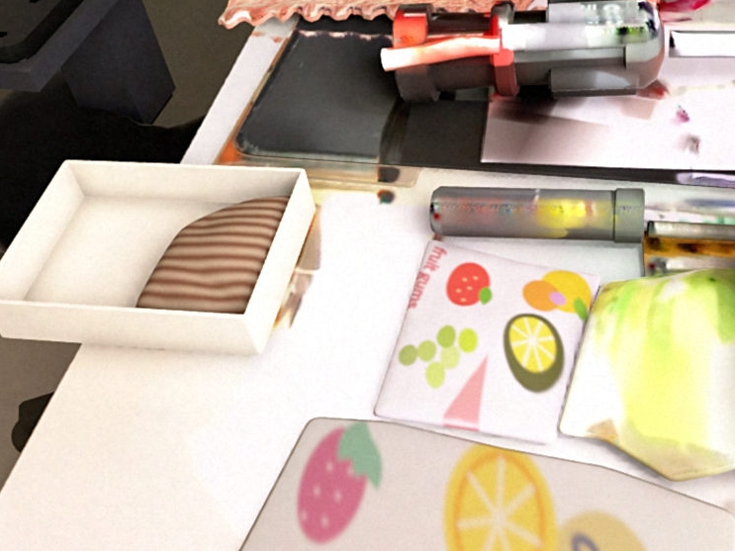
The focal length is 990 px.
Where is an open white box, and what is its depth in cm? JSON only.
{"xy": [45, 279], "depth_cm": 38.1}
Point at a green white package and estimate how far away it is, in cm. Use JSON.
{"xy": [720, 343], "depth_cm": 31.7}
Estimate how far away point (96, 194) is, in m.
0.410
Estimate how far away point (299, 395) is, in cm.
33.6
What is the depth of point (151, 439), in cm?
32.9
